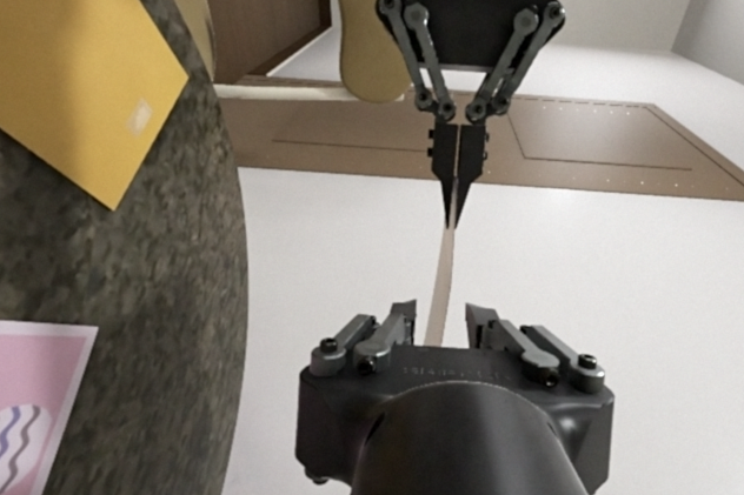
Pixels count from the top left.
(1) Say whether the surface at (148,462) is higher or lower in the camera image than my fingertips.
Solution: lower
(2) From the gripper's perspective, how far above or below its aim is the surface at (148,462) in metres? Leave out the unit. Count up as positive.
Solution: -0.147
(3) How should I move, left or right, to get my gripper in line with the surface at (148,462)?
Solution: left
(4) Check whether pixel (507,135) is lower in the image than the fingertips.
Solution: no
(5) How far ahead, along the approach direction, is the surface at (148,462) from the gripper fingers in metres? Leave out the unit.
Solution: 0.070
